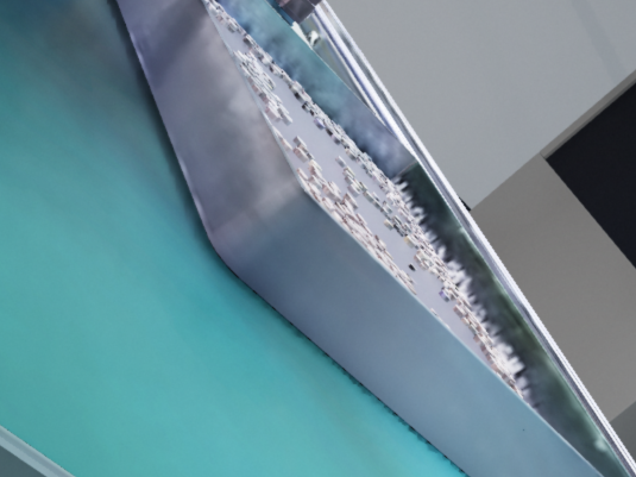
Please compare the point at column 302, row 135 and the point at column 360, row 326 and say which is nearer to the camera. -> the point at column 360, row 326
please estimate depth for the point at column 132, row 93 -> 37.2 cm
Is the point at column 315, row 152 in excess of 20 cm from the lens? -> yes
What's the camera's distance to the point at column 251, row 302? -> 31.9 cm
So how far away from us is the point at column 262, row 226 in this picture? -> 32.1 cm
